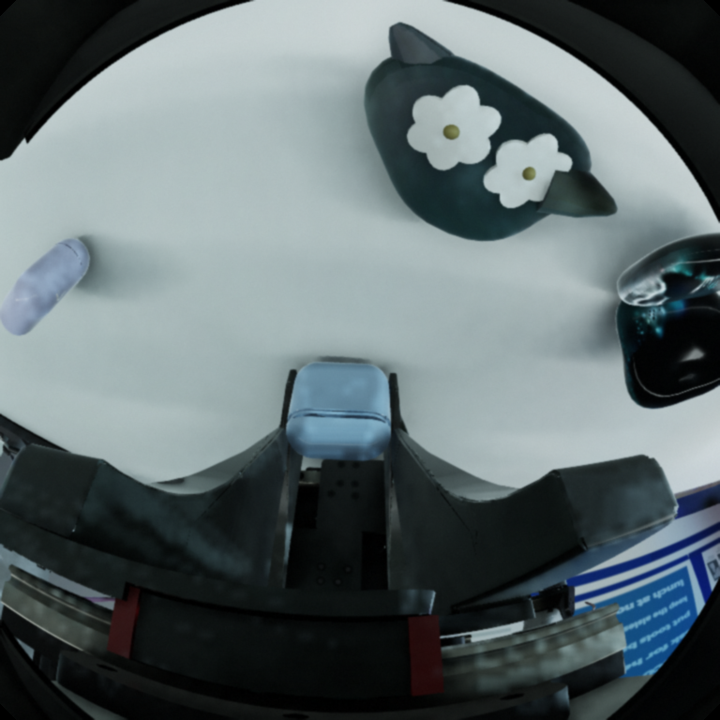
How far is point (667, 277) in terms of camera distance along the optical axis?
84 millimetres

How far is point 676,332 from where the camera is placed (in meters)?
0.12

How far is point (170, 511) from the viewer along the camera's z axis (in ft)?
0.16

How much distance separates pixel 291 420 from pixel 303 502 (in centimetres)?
9.9

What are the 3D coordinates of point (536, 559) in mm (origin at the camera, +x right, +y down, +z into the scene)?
(22, 25, 34)

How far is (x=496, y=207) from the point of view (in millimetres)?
83

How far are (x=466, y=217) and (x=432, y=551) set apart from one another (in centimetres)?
9.1

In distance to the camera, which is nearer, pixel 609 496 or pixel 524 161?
pixel 609 496

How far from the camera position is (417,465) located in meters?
0.10

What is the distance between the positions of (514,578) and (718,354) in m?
0.18

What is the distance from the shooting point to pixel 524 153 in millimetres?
68

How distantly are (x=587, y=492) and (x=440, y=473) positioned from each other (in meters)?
0.06

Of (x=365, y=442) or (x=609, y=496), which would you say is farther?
(x=365, y=442)

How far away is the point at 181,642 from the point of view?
20mm

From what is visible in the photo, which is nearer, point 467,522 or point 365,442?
point 467,522

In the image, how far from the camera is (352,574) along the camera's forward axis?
0.524 feet

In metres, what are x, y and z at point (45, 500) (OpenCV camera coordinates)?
(-0.039, 0.017, 0.027)
